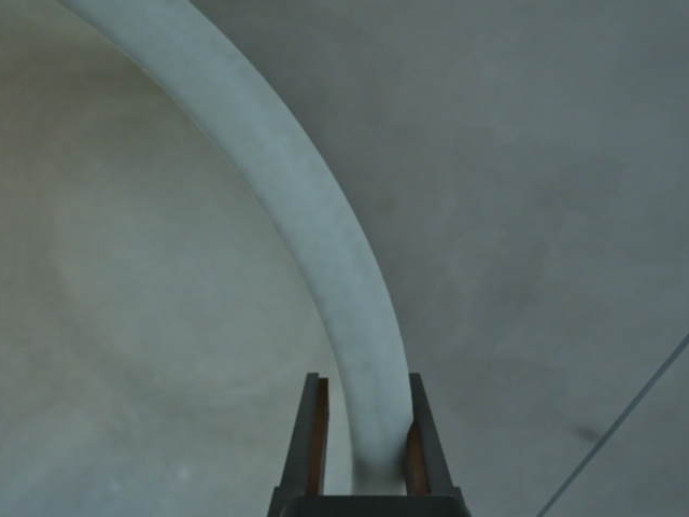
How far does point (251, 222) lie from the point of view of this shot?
23.3 cm
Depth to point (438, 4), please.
17.9 cm
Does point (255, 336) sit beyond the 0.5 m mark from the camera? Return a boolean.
false
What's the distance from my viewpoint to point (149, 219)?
24.9 cm
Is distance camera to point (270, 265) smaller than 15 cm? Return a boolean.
false
